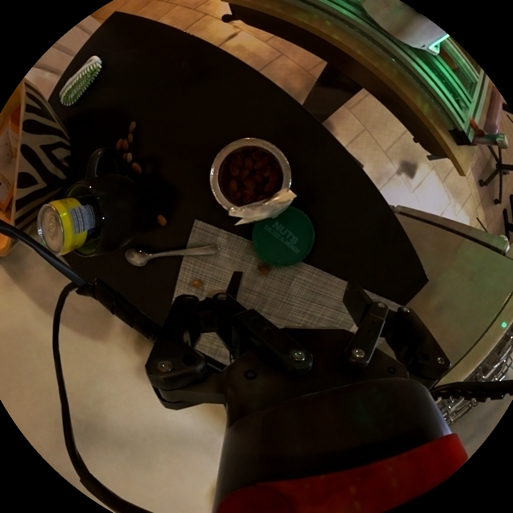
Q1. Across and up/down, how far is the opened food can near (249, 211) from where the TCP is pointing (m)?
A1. left: 0.042 metres, up: 0.049 metres

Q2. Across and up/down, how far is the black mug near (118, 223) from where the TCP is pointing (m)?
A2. left: 0.189 metres, up: 0.046 metres

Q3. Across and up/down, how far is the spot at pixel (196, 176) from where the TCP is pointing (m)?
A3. left: 0.120 metres, up: 0.092 metres

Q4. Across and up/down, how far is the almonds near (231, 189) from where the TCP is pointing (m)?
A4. left: 0.064 metres, up: 0.072 metres

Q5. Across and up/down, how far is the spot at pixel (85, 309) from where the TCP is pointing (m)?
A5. left: 0.378 metres, down: 0.125 metres

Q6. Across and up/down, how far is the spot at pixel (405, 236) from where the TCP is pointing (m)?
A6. right: 0.216 metres, up: 0.012 metres

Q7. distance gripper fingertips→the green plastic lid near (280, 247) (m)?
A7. about 0.116 metres

